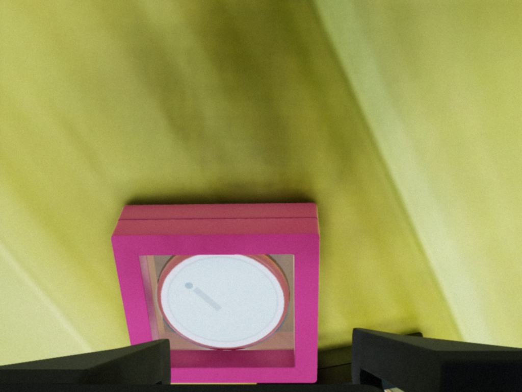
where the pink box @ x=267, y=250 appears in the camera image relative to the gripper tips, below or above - above
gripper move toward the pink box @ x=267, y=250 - right 2 millimetres / up 23 millimetres / forward 27 millimetres
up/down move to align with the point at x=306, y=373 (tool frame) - down 29 millimetres
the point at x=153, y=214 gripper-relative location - left 36 millimetres / up 32 millimetres / forward 38 millimetres
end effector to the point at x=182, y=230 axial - 28 millimetres
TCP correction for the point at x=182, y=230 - left 26 millimetres / up 30 millimetres
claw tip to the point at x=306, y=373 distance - 55 millimetres
